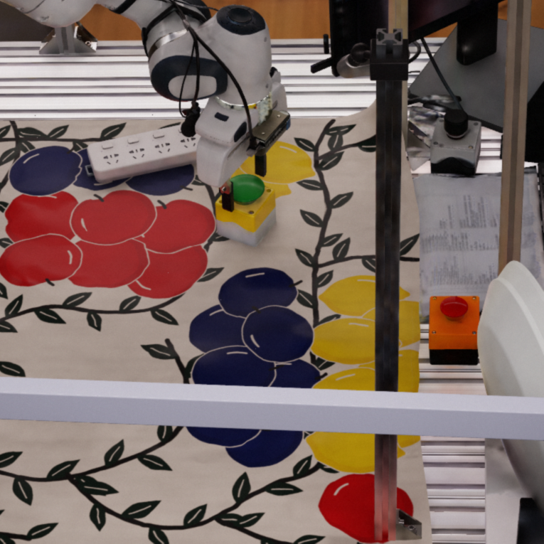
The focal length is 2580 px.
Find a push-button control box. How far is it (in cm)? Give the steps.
Location: (461, 141)
Endpoints: (453, 173), (457, 109)
Size in the image = sqrt((457 - 453)^2 + (173 - 109)^2) = 64 px
Physical size: about 10.2 cm
Distance from the camera = focal length * physical size / size in the image = 2580 * 10.2 / 64 = 411.2 cm
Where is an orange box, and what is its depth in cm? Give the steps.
Location: (462, 316)
Endpoints: (454, 296), (454, 364)
Size in the image = 364 - 296 = 68 px
Physical size: about 10.3 cm
Distance from the camera = focal length * physical size / size in the image = 2580 * 10.3 / 68 = 390.8 cm
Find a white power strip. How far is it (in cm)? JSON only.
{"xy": [118, 154], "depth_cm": 408.8}
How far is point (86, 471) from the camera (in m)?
3.654
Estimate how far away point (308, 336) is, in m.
3.812
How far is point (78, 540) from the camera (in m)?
3.565
